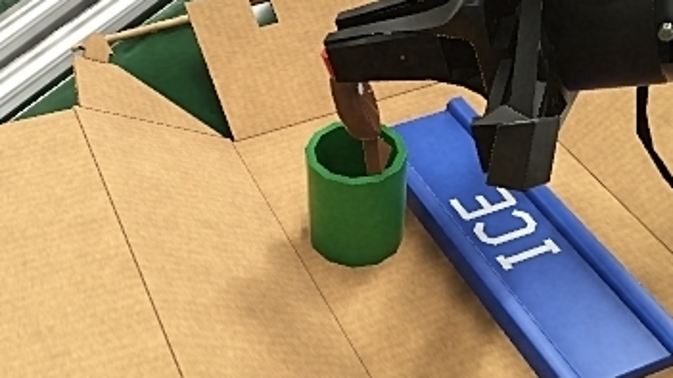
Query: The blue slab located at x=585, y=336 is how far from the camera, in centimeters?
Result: About 43.2 cm
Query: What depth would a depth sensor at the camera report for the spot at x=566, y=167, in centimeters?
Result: About 52.9 cm
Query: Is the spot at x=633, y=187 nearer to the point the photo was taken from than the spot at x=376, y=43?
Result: Nope
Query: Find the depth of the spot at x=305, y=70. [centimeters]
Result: About 57.2 cm
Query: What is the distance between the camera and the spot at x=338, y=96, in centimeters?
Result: About 42.1 cm
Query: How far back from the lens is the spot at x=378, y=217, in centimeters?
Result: About 45.6 cm
